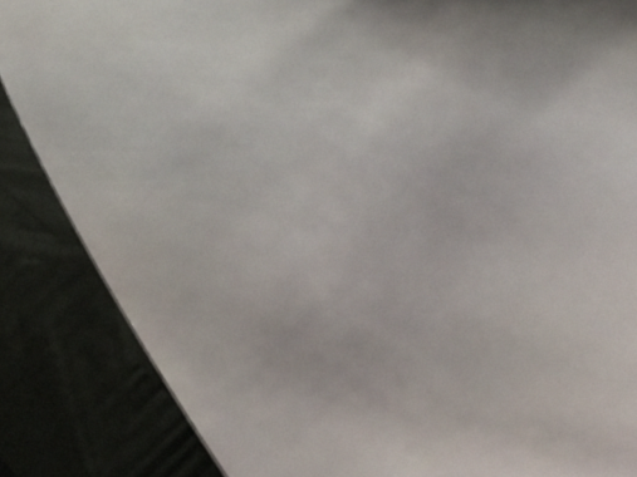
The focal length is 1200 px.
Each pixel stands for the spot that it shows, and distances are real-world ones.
distance between the point at (88, 69) and the point at (525, 55): 0.100m
distance between the point at (623, 255) and the point at (171, 342): 0.085m
distance between the point at (505, 10) and the point at (25, 408): 0.923m
greater camera distance (the point at (525, 55), the point at (25, 408)): the point at (25, 408)
the point at (505, 10) depth: 0.260m
the point at (623, 255) camera distance: 0.220m
depth order the point at (168, 452) vs the point at (88, 69) - farther: the point at (168, 452)
